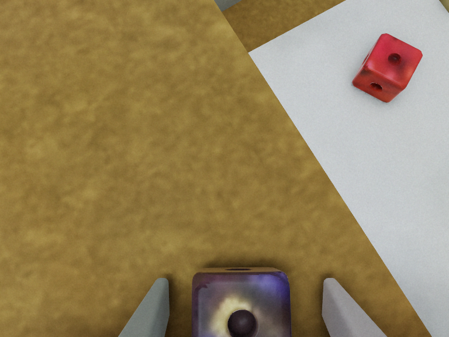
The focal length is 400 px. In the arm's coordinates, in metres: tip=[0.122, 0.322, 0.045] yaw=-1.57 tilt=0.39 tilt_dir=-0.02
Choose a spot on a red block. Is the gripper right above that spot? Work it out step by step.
Red block: pixel (396, 71)
Spot straight below the gripper: (244, 294)
Gap right in the image ~ 0.115 m
Gap up in the image ~ 0.142 m
Image right, in the arm's axes = (cos(yaw), sin(yaw)) = (cos(-1.57), sin(-1.57)) = (0.001, -1.000)
Image up, in the arm's axes = (-sin(yaw), cos(yaw)) = (1.000, 0.001)
Move = gap right * image right + gap up * image up = 0.115 * (0.001, -1.000) + 0.142 * (1.000, 0.001) = (0.142, -0.115) m
Goal = tip + move = (0.122, 0.322) + (0.142, -0.115) = (0.264, 0.207) m
Length of the move = sqrt(0.142**2 + (-0.115)**2) = 0.183 m
Lined up (within 0.02 m)? 0.183 >= 0.02, so no
